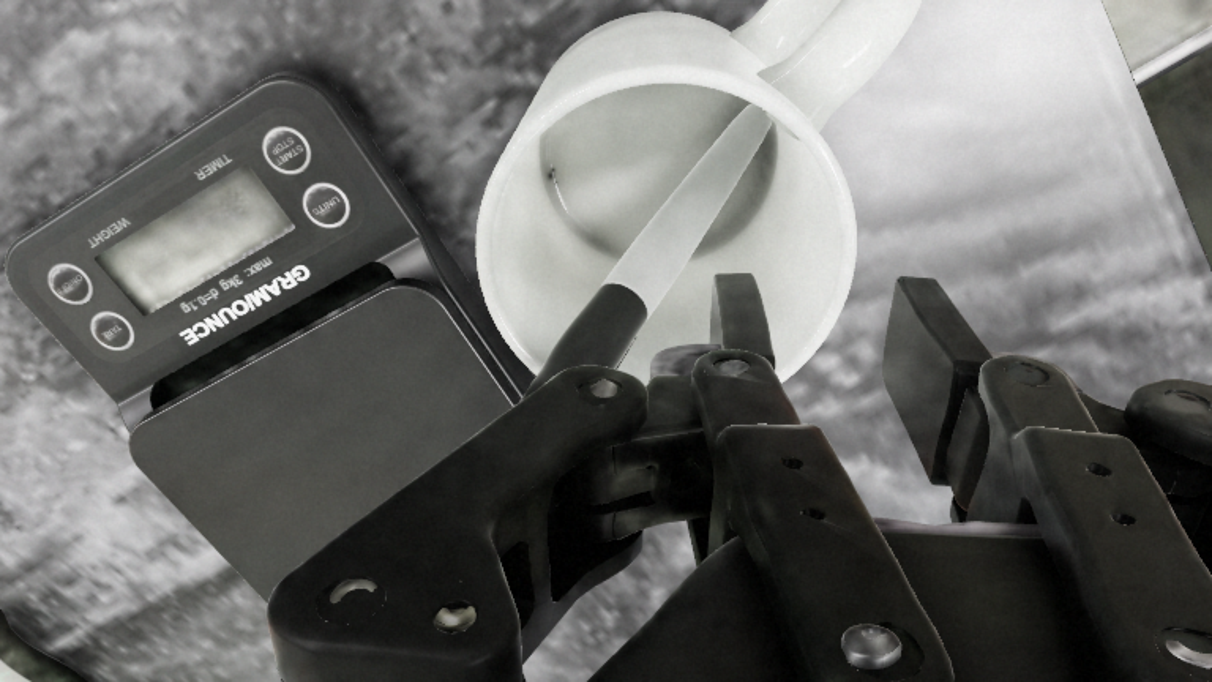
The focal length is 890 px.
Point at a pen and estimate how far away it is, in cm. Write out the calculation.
Position in the image: (693, 209)
Edge pixels: (674, 191), (713, 219)
Span in pixels = sqrt((713 - 674)**2 + (219 - 191)**2) = 48 px
Actual span ~ 1.2 cm
Depth = focal length * actual span / span in pixels = 890 * 1.2 / 48 = 22.2 cm
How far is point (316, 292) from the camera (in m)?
0.291
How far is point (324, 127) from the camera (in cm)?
26.2
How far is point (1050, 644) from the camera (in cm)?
8.1
